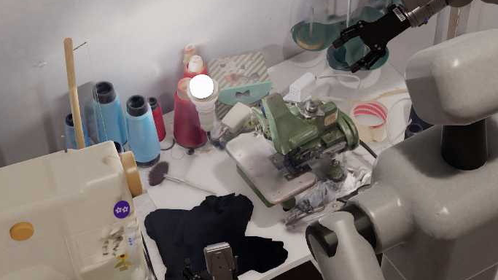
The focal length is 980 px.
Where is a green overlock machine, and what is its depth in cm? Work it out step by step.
Location: (307, 135)
Edge pixels: (248, 185), (338, 109)
Size in the image = √((338 - 248)² + (185 - 109)²) = 118 px
Physical size ≈ 25.1 cm
Depth = focal length × physical size / size in the image = 980 × 25.1 / 118 = 208.5 cm
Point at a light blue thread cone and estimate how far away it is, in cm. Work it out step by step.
Location: (137, 142)
Edge pixels: (126, 134), (155, 127)
Size in the image = √((155 - 126)² + (134 - 127)²) = 30 px
Physical size ≈ 6.6 cm
Depth = focal length × physical size / size in the image = 980 × 6.6 / 30 = 215.6 cm
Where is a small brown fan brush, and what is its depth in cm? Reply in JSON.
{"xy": [158, 176], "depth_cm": 218.9}
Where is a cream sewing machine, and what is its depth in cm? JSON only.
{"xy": [20, 209], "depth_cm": 178.5}
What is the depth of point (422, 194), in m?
1.518
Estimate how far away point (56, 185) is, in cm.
180.8
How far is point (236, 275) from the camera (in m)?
1.878
